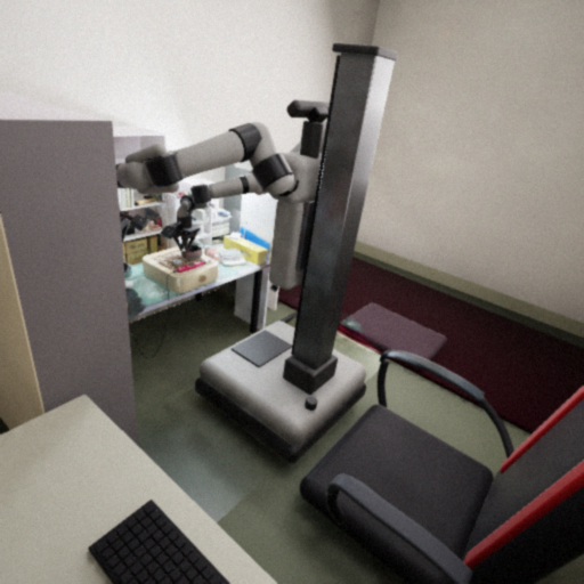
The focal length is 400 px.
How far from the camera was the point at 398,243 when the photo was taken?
2.966 meters

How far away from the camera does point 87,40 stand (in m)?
1.369

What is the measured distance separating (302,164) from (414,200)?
1895 mm

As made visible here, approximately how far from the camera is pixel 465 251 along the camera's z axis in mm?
2682

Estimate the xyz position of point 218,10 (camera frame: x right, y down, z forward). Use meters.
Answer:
(-0.313, -1.195, 1.707)

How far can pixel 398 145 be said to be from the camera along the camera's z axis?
9.022 ft

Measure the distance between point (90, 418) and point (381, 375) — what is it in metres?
0.984

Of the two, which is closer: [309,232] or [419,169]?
[309,232]

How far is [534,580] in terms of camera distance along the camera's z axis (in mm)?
805

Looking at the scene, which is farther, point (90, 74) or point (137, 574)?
point (90, 74)

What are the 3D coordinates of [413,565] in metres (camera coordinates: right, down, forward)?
(0.305, 0.685, 1.008)

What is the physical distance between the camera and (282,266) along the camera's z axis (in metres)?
1.262

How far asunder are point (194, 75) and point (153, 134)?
0.427m

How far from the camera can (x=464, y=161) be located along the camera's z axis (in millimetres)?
2522

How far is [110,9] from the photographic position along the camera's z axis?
1.387 metres

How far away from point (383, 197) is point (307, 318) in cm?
190.2

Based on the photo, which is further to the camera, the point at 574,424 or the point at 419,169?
the point at 419,169
